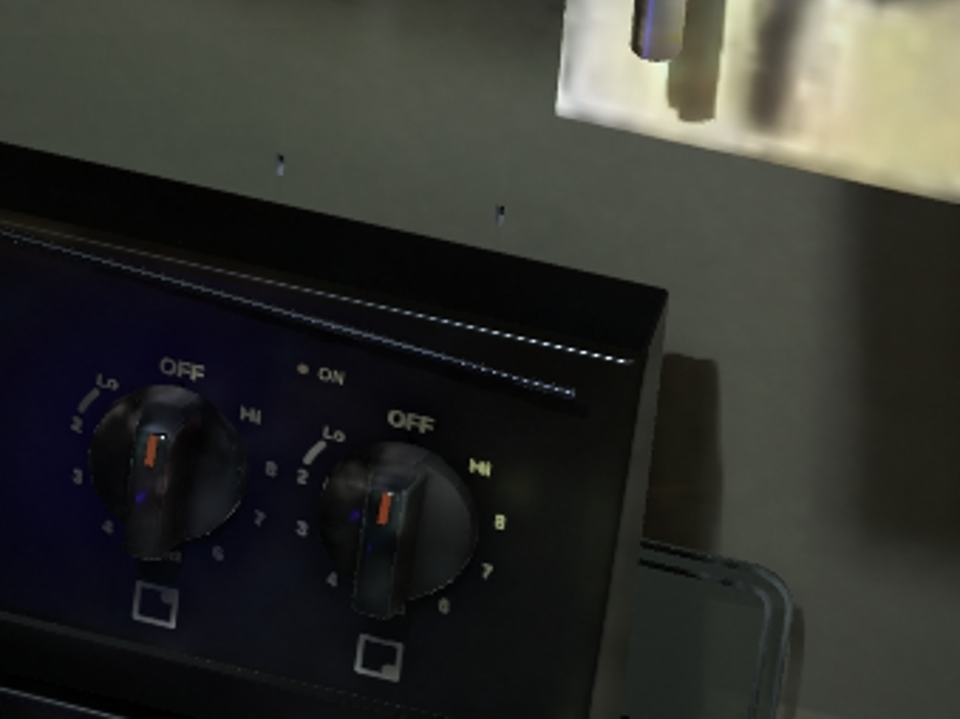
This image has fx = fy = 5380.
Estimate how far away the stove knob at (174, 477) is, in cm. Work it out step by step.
Physical size ≈ 5.0 cm
Endpoints: (134, 390), (200, 534)
Size in pixels = √((200 − 134)² + (534 − 390)²) = 158 px
Distance = focal length × physical size / size in pixels = 5380 × 5.0 / 158 = 170.3 cm
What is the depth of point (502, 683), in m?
1.669
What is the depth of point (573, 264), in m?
1.729
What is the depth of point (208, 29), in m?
1.712
